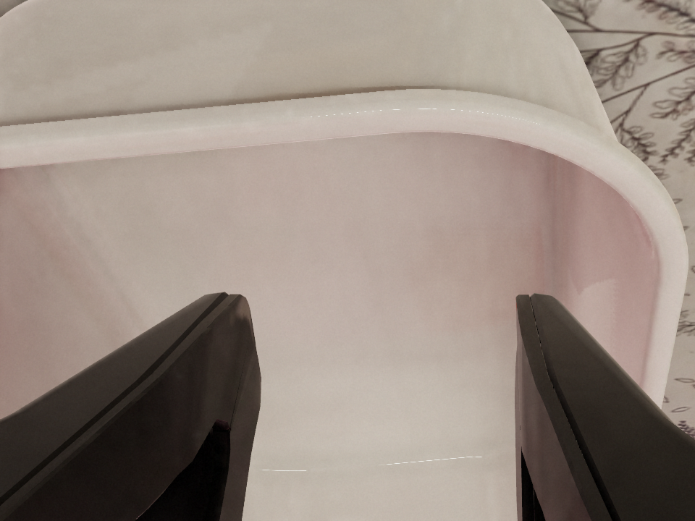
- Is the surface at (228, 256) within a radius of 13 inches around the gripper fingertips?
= Yes.
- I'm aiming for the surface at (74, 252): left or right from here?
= left
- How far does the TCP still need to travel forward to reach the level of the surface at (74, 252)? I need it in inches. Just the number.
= 4.9
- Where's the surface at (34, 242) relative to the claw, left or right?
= left
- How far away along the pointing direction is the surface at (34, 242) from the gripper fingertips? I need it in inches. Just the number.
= 4.5
